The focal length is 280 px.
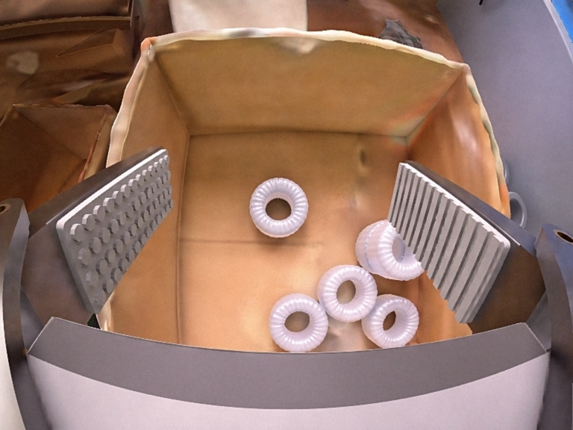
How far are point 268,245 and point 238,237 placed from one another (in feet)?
0.124

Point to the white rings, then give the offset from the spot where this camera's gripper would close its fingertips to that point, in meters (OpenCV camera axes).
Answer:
(282, 334), offset (-0.003, 0.143, 0.177)

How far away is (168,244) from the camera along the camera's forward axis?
0.288m

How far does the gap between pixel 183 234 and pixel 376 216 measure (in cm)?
24.8

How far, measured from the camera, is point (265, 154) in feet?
1.155

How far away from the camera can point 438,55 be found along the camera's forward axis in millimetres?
201

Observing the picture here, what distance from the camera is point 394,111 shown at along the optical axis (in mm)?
303

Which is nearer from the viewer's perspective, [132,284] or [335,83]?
[132,284]

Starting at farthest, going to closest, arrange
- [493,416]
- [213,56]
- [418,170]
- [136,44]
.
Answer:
[136,44], [213,56], [418,170], [493,416]

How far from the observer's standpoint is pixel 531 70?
0.258m

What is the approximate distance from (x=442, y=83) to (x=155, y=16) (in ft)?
1.674

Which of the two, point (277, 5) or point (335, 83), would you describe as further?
point (277, 5)

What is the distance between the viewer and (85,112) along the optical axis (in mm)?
367

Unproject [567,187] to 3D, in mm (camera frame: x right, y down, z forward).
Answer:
(379, -37, 233)

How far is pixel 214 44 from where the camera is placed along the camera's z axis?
19.3cm

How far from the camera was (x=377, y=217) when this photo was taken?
0.347 meters

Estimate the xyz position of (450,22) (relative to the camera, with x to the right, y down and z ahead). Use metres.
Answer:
(0.352, -0.414, 0.418)

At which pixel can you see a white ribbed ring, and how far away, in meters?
(287, 227), 0.296 meters

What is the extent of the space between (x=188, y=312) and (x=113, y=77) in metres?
0.405
